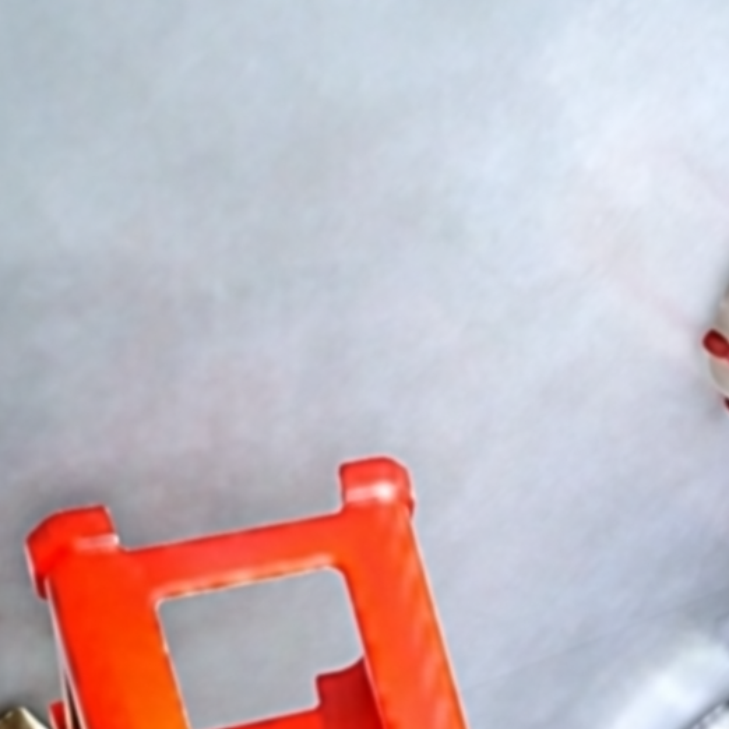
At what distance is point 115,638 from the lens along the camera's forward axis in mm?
100

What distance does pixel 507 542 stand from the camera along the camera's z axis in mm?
201

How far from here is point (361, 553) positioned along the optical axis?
11.0 centimetres

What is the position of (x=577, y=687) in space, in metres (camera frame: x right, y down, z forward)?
(0.048, 0.073, 0.270)

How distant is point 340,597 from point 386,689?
0.252 ft

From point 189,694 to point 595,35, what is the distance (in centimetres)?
10.6

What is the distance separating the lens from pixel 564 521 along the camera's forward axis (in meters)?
0.210

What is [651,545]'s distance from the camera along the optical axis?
0.798ft

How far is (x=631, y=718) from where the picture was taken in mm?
311

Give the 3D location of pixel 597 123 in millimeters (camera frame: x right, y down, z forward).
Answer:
(29, -30, 144)

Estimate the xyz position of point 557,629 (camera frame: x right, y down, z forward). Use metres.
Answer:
(0.039, 0.053, 0.240)

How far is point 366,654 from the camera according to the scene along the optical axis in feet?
0.339

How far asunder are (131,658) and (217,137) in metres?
0.048

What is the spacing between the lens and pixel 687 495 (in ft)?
0.783

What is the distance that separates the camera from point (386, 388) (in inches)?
5.95

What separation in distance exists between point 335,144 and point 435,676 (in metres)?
0.053
